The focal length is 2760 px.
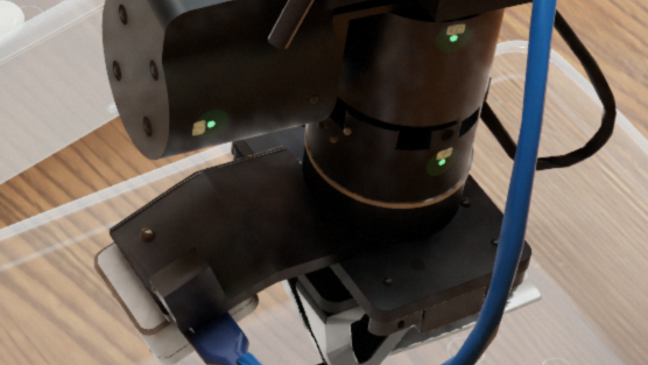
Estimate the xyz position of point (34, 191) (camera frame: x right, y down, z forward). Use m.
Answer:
(-0.124, 0.004, 1.184)

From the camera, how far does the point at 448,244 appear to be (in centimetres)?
94.1

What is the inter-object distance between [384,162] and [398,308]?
0.05m

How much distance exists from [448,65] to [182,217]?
11.4 cm

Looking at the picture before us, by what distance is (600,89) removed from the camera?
0.94 m

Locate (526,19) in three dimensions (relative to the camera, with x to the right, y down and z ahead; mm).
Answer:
(94, -76, 1285)

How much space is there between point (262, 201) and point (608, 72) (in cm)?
36.5

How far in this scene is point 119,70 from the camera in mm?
878

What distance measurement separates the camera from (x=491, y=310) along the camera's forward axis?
0.81 meters

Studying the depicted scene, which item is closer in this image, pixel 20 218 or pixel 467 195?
pixel 467 195

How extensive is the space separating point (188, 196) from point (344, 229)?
0.180 ft

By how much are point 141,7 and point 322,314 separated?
0.507ft

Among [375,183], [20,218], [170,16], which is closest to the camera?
[170,16]

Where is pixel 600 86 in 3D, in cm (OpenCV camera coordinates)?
(9.4, -3.2, 93.5)

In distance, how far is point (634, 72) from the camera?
4.155 ft

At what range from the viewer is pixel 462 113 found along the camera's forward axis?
903 millimetres

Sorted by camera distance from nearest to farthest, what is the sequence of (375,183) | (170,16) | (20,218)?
(170,16)
(375,183)
(20,218)

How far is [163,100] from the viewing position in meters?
0.84

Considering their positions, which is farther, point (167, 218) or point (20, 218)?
point (20, 218)

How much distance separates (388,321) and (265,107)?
0.333ft

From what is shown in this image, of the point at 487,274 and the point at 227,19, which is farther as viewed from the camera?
the point at 487,274

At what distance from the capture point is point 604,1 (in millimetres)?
1298

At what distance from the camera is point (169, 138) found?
33.45 inches
